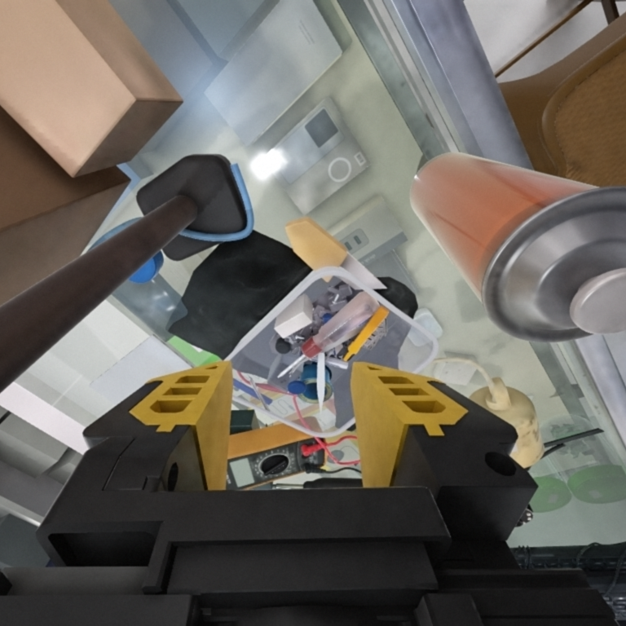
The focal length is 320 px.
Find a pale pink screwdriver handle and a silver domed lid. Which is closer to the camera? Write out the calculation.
Pale pink screwdriver handle: at (341, 328), depth: about 28.8 cm
Silver domed lid: at (582, 270), depth: about 11.2 cm
Comparison: 11.2 < 28.8
Closer to the camera: silver domed lid
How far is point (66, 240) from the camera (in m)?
0.256
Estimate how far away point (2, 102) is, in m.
0.187
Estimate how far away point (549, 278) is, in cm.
11.6
